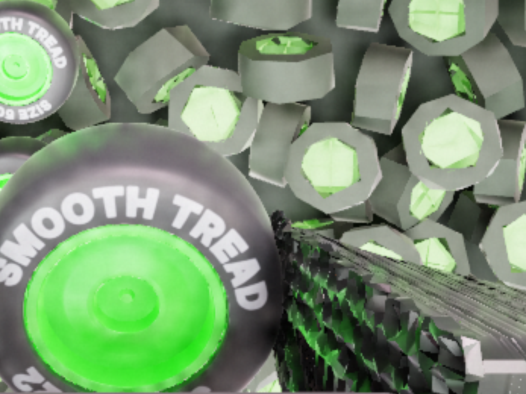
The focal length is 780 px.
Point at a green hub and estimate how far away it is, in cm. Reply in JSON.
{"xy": [99, 294], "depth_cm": 12.5}
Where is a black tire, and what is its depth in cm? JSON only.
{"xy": [99, 165], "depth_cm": 11.3}
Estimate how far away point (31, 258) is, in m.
0.116
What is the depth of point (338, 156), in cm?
39.9
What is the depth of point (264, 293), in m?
0.118
